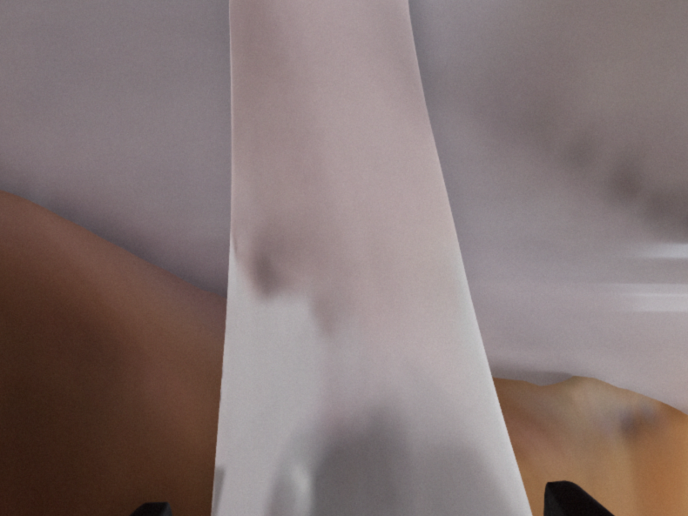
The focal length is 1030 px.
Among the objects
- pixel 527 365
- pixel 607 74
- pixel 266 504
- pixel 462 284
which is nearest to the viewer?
pixel 266 504

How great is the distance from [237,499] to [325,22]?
6.1 cm

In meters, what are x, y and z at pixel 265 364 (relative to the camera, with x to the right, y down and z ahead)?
(-0.008, 0.011, 0.111)

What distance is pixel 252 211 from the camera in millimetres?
118

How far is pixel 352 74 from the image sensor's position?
130mm

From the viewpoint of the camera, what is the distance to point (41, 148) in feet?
0.610

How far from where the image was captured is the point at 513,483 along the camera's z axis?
119 mm

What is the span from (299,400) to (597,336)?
9.9cm

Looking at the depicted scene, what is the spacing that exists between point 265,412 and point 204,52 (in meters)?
0.093

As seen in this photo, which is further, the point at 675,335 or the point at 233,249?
the point at 675,335

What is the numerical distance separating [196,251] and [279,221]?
72mm

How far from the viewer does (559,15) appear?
0.178m

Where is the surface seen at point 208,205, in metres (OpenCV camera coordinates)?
(-0.024, -0.009, 0.184)

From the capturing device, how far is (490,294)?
184 millimetres

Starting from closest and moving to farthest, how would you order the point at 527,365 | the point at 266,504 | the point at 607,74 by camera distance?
the point at 266,504, the point at 607,74, the point at 527,365

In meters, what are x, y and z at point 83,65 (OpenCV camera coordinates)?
(-0.047, -0.035, 0.185)

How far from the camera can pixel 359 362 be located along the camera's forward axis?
10.8 centimetres

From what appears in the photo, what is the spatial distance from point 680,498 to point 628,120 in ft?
0.285

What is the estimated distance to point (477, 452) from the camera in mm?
115

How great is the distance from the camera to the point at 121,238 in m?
0.186

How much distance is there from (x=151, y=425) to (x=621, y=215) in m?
0.093

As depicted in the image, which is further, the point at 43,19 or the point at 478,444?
the point at 43,19

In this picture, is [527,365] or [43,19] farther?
[527,365]
